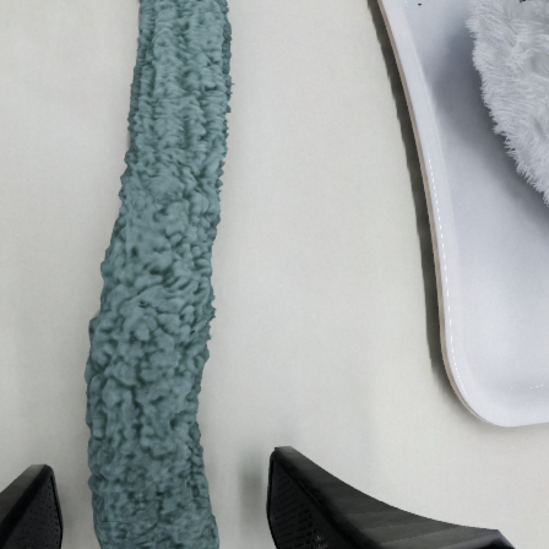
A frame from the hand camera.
**Question:** Tell me the distance from the viewpoint to the green scarf located at [173, 135]. Answer in centimeters.
**Answer:** 13.8cm

**Question:** the depth at pixel [246, 254]? Answer in centimeters.
**Answer:** 15.6cm

**Question:** I'd like the distance from the camera to pixel [326, 525]. Answer in centimeters.
**Answer:** 7.6cm

**Question:** what is distance between the green scarf located at [173, 135] and pixel [63, 275]
Answer in centimeters.
**Answer:** 5.7cm

